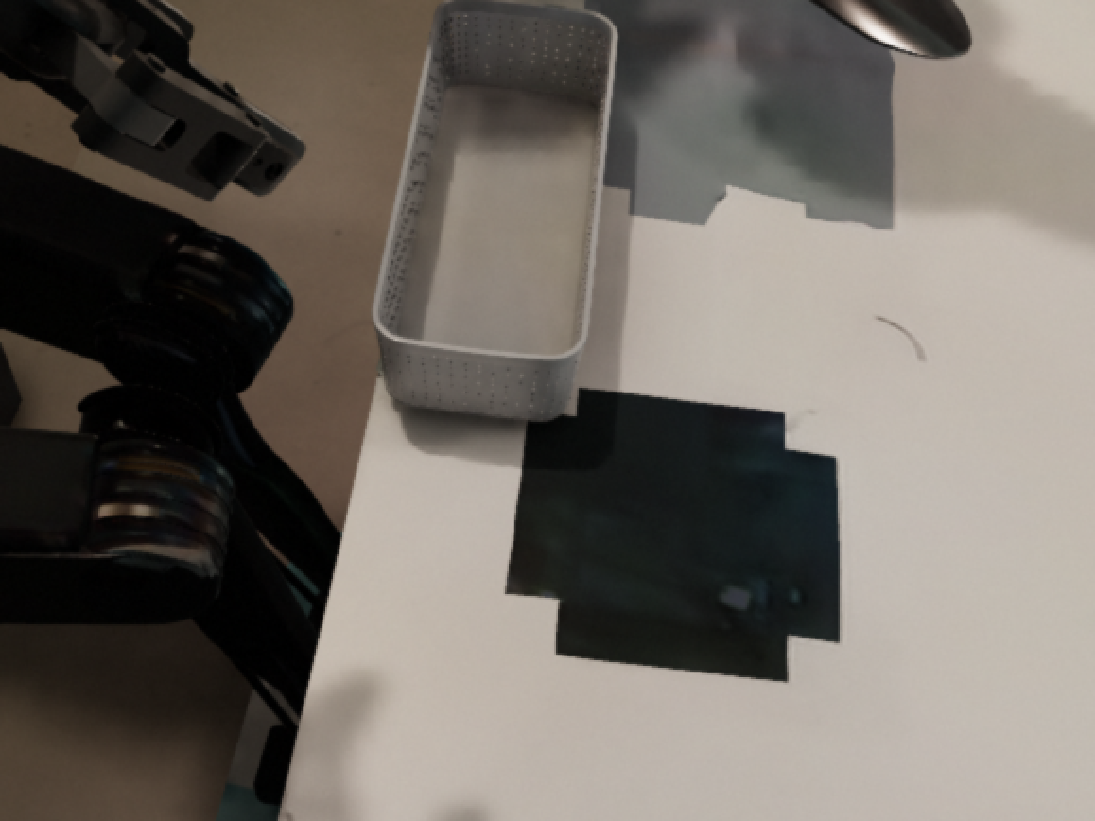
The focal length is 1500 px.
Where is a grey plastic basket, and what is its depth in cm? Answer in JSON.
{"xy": [515, 224], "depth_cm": 80.3}
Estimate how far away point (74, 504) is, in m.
0.92
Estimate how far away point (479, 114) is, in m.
0.85
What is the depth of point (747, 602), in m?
0.69
